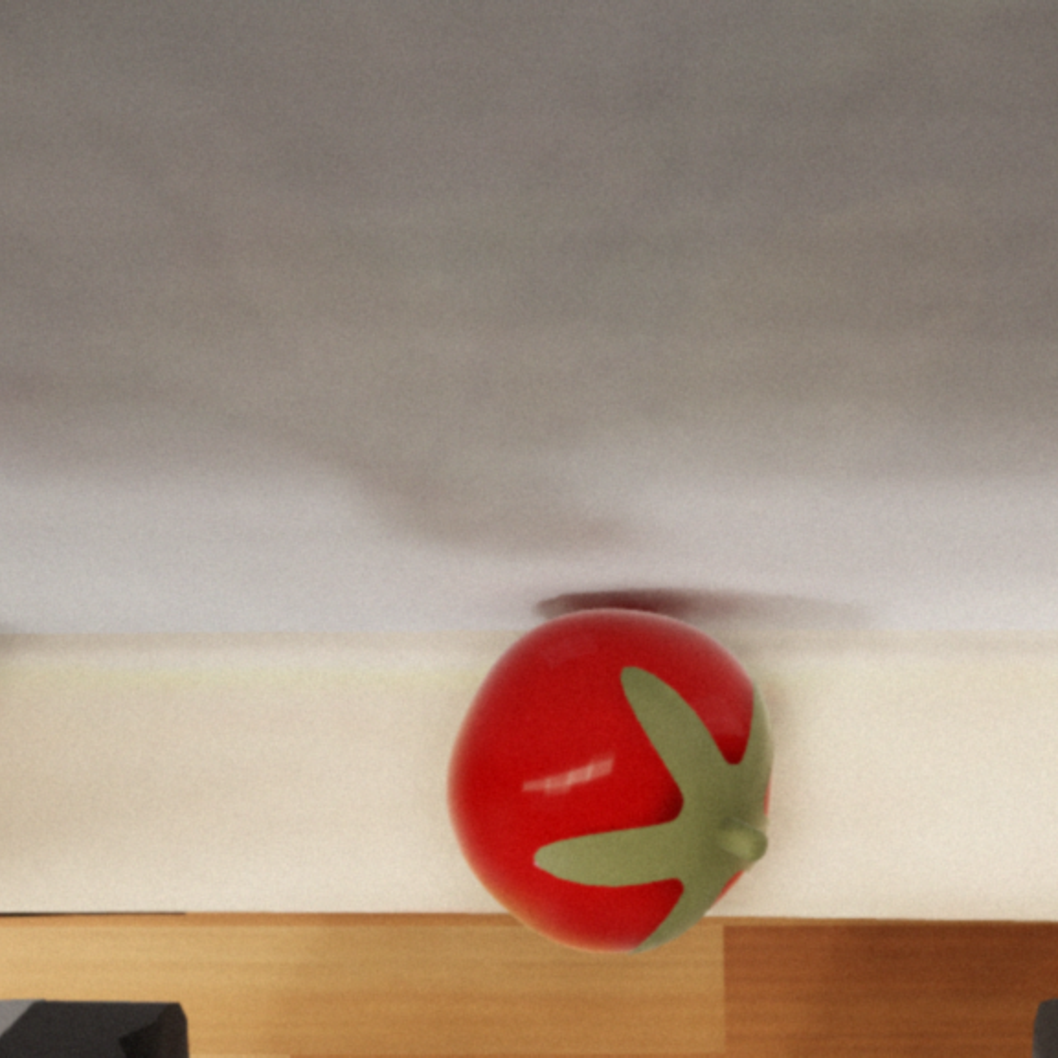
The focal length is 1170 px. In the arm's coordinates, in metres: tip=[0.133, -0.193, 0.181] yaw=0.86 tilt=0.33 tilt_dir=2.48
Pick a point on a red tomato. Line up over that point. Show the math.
Red tomato: at (621, 844)
Where the gripper would land: (616, 893)
Error right in the picture ≈ 0.001 m
Error up in the picture ≈ 0.016 m
Picture right, in the arm's axes = (cos(yaw), sin(yaw)) = (cos(0.86), sin(0.86)) = (0.652, 0.758)
Picture up, in the arm's axes = (-sin(yaw), cos(yaw)) = (-0.758, 0.652)
Move = error right * picture right + error up * picture up = 0.001 * (0.652, 0.758) + 0.016 * (-0.758, 0.652) = (-0.011, 0.011) m
New position = tip + move = (0.133, -0.193) + (-0.011, 0.011) = (0.122, -0.182) m
Length of the move = sqrt((-0.011)^2 + 0.011^2) = 0.016 m
Lined up before the move (within 0.02 m)? 0.016 < 0.02, so yes
